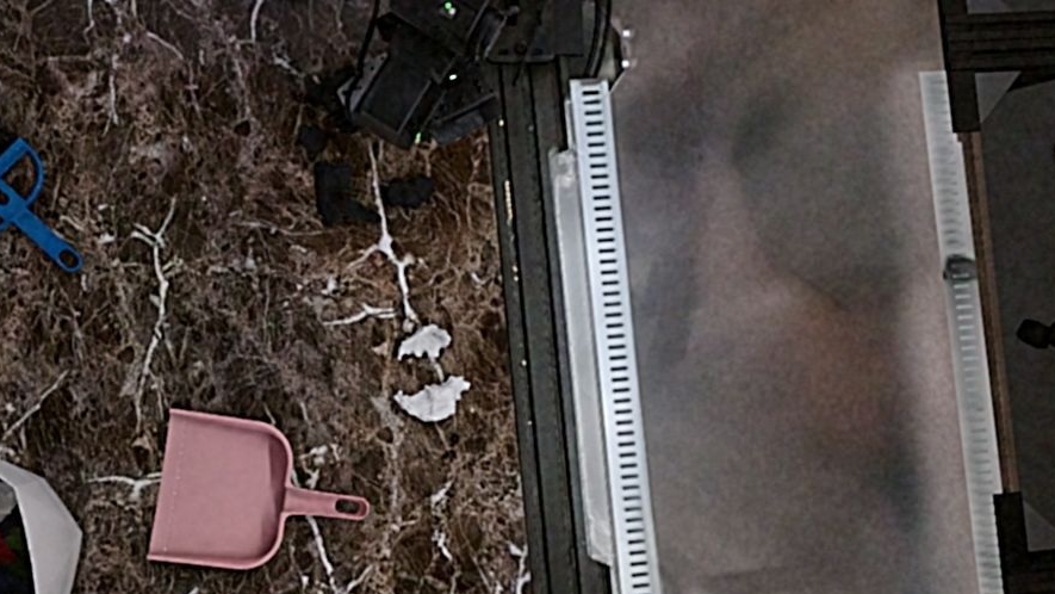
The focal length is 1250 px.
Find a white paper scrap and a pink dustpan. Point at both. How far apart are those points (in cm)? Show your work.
White paper scrap: at (428, 398), depth ≈ 122.3 cm
Pink dustpan: at (208, 470), depth ≈ 120.3 cm
Difference across the image ≈ 22.2 cm
Depth difference = 122.3 - 120.3 = 2.0 cm
Distance = √(difference across the image² + depth difference²) = √(22.2² + 2.0²) = 22.3 cm
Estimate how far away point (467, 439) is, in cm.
124.1
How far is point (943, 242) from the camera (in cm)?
132.1
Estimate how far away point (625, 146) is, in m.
1.279
